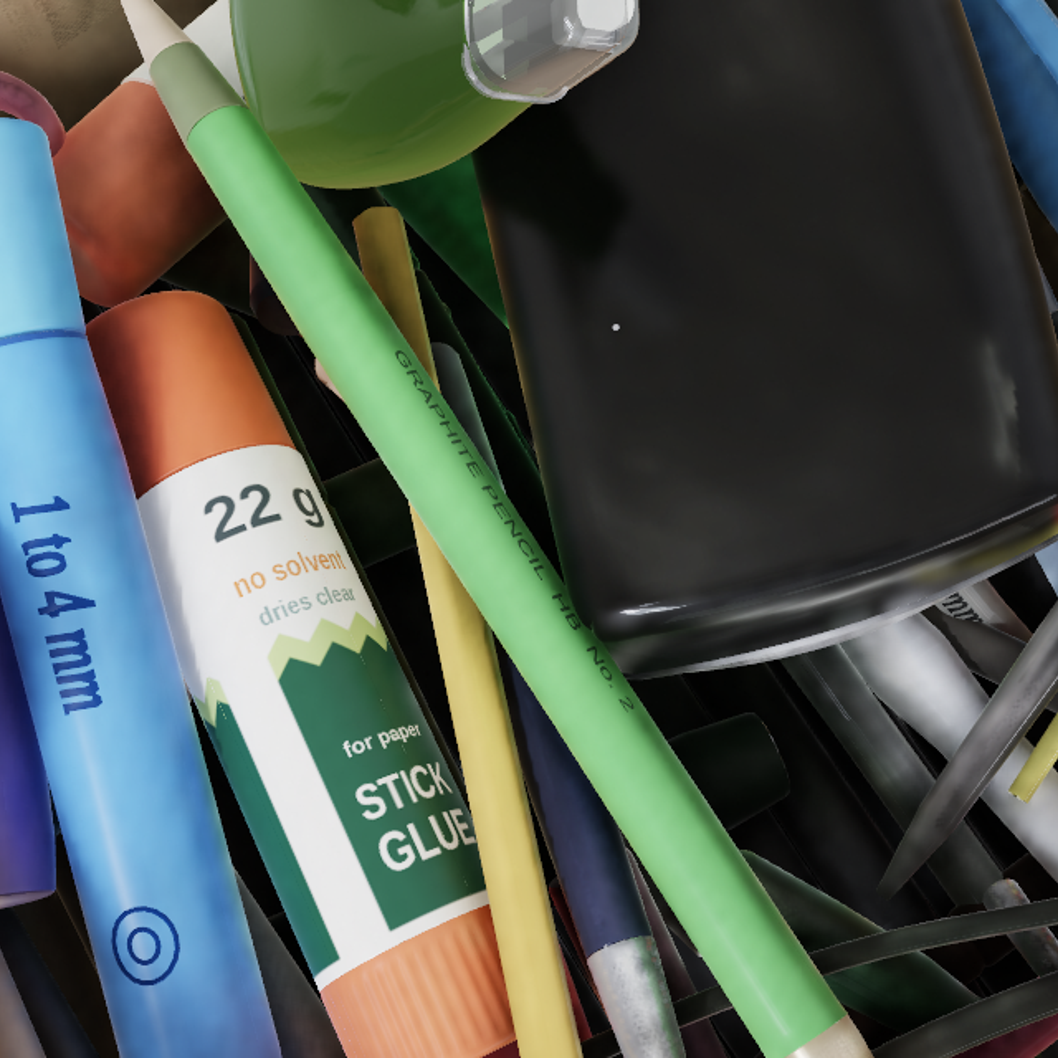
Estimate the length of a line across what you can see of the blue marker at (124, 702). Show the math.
True size: about 1.6 cm
Endpoints: (34, 726), (185, 686)
Apparent size = sqrt((185 - 34)^2 + (726 - 686)^2) = 156 px
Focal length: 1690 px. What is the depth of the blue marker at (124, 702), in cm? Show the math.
Distance from the camera = focal length * true size / apparent size = 1690 * 1.6 / 156 = 17.3 cm
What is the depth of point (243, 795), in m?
0.188
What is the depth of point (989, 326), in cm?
18.4
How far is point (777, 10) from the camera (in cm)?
19.7
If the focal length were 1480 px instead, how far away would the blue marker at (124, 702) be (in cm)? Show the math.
Distance from the camera = focal length * true size / apparent size = 1480 * 1.6 / 156 = 15.2 cm
